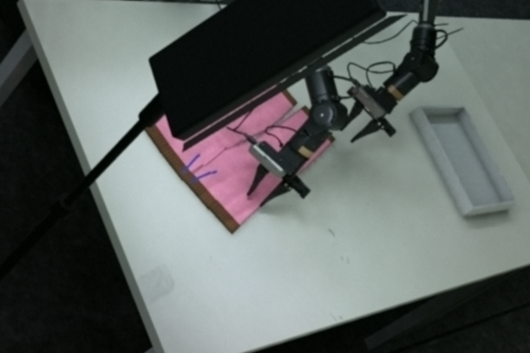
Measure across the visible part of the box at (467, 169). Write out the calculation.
True span ≈ 31.4 cm
Opposite edges: (433, 105), (491, 212)
Span in pixels = √((491 − 433)² + (212 − 105)²) = 122 px
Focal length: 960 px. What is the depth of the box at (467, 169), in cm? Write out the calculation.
Depth = focal length × true span ÷ span in pixels = 960 × 31.4 ÷ 122 = 247.1 cm
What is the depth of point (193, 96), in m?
1.443
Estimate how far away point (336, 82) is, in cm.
238.8
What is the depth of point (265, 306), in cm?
183.6
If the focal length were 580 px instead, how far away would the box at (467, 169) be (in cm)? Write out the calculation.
Depth = focal length × true span ÷ span in pixels = 580 × 31.4 ÷ 122 = 149.3 cm
